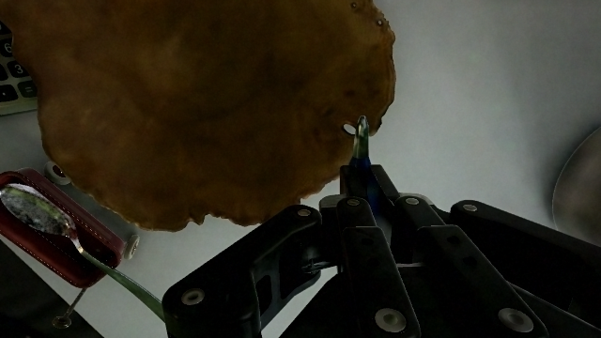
Which is farther away in this picture, the metal spoon at pixel <34, 209> or the blue pen at pixel <359, 152>? Answer in a sentence.

The metal spoon is more distant.

Give an estimate of the distance between the blue pen at pixel <359, 152> and the spot at <179, 180>. Answer in a sentence.

The distance is about 15.2 cm.

What's nearer the camera in this picture, the spot at <357, 33> or the spot at <187, 227>? Answer in a sentence.

The closer one is the spot at <357, 33>.

What's the range from the camera to the spot at <456, 320>? Answer in a sentence.

It's 7.7 cm away.

From where the camera is, is the spot at <98, 319> the more distant one compared to the spot at <179, 180>?

Yes

